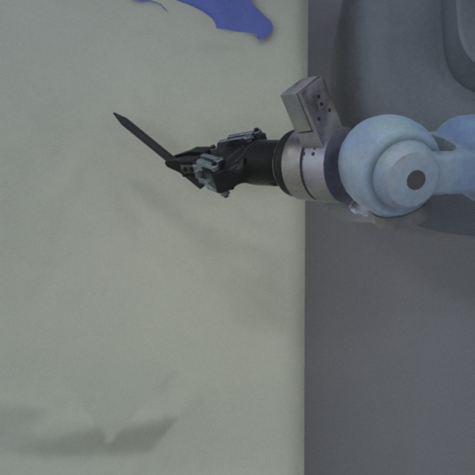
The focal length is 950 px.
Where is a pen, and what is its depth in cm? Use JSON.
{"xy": [132, 127], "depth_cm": 110.9}
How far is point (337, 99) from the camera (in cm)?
163.1
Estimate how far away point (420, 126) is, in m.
0.886
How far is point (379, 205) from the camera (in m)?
0.886
